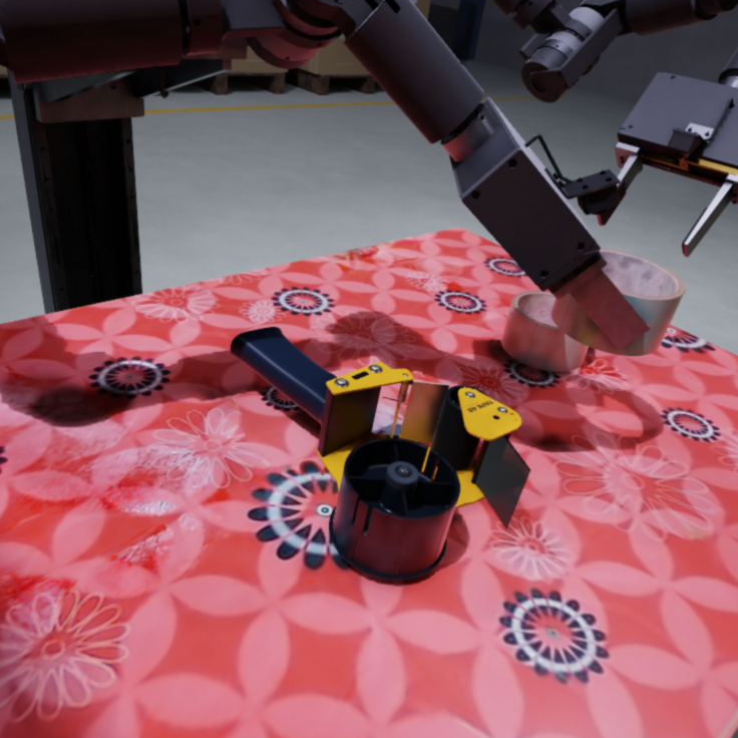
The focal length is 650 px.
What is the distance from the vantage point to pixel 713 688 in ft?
1.22

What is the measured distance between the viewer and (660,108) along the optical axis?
696mm

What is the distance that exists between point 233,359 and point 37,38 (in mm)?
310

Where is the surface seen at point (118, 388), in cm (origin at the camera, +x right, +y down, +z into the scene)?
(-20.7, 1.6, 54.0)

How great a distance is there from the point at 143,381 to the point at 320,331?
0.19m

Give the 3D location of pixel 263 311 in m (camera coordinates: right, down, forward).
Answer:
(-0.111, -0.060, 0.685)

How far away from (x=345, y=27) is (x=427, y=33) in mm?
50

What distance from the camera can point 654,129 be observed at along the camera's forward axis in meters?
0.69

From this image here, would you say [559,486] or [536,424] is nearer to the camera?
[559,486]

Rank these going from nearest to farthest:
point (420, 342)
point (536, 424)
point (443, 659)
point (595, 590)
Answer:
point (443, 659) → point (595, 590) → point (536, 424) → point (420, 342)

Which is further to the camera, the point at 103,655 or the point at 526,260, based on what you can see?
the point at 526,260

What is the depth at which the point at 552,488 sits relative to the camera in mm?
504

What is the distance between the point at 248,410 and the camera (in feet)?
1.76

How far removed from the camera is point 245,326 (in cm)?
65.3

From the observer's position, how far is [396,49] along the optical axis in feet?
1.29

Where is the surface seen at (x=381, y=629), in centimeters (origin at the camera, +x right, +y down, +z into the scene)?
(0.7, 15.1, 37.8)

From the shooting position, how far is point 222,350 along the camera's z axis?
2.001ft

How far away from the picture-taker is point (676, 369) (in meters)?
0.69

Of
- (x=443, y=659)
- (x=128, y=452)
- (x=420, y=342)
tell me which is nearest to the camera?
(x=443, y=659)

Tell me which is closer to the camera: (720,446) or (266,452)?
(266,452)

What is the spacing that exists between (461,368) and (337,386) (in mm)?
212

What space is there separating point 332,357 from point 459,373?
4.88 inches

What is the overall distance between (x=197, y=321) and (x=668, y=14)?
66.0 cm
